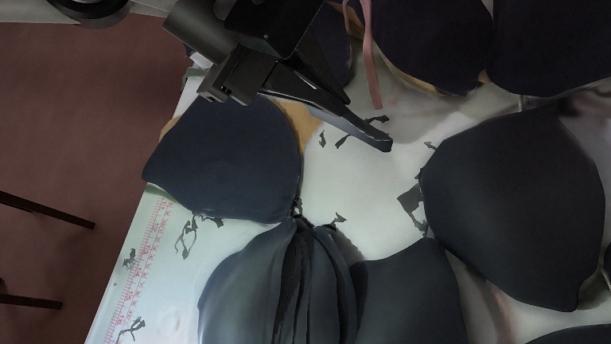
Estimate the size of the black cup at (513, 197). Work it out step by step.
Physical size ≈ 16.0 cm
Edges: (488, 118), (548, 308)
Size in the image = √((548 - 488)² + (308 - 118)²) = 199 px
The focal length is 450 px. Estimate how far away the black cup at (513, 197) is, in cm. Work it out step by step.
Depth = focal length × physical size / size in the image = 450 × 16.0 / 199 = 36.2 cm
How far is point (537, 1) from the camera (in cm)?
35.6
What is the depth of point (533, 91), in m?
0.379
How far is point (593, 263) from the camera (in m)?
0.313
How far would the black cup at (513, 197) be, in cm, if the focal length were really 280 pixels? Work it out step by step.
Depth = focal length × physical size / size in the image = 280 × 16.0 / 199 = 22.5 cm
